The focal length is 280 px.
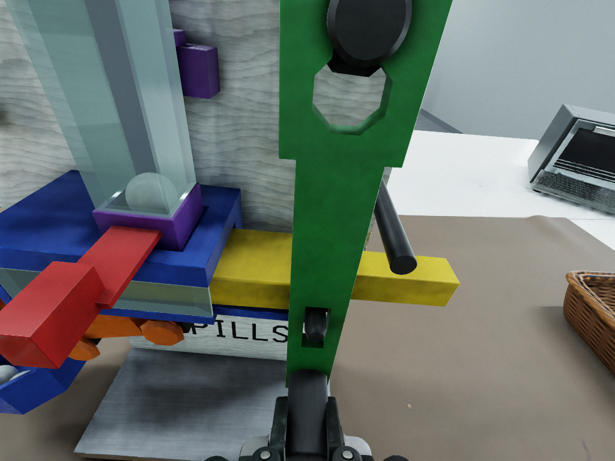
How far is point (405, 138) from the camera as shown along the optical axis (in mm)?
75

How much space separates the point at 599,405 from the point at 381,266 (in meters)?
0.360

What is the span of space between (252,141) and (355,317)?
0.276 m

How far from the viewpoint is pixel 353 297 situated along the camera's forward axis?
149 mm

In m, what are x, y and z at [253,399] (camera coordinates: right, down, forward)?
(-0.049, 0.155, 0.254)

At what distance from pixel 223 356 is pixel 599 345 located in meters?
0.440

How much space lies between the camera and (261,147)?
5.88 inches

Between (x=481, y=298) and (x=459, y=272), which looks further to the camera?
(x=459, y=272)

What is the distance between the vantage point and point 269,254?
0.143m

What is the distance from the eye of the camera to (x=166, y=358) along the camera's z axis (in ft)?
0.897

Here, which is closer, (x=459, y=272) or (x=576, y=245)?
(x=459, y=272)

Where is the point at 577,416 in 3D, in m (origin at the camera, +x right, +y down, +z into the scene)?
(0.281, 0.194, 0.289)

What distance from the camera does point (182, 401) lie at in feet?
0.806

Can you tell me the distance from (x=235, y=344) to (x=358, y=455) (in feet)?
0.599

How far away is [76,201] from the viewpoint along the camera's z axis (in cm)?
13.8

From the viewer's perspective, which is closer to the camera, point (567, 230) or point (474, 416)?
point (474, 416)

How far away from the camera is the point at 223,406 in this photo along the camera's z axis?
0.247m
